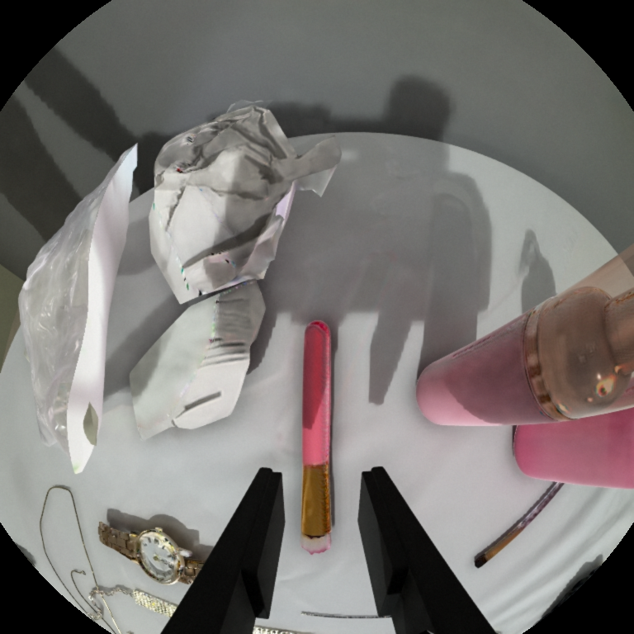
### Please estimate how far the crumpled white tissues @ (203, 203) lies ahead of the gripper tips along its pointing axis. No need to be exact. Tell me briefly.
Approx. 1 inch.

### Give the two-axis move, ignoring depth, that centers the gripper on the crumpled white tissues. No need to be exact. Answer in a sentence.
Correction is 2 inches to the left and 4 inches up.

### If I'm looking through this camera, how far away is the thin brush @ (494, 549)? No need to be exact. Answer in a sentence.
It's roughly 3 inches from the lens.

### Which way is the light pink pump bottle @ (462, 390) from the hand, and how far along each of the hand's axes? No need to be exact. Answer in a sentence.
Shift 2 inches to the right, 1 inch up and 0 inches forward.

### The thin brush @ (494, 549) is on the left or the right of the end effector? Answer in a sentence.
I'm going with right.

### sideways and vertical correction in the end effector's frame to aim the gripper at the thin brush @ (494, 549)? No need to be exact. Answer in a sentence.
The sideways and vertical offset from the gripper's axis to the thin brush @ (494, 549) is 4 inches to the right and 3 inches down.

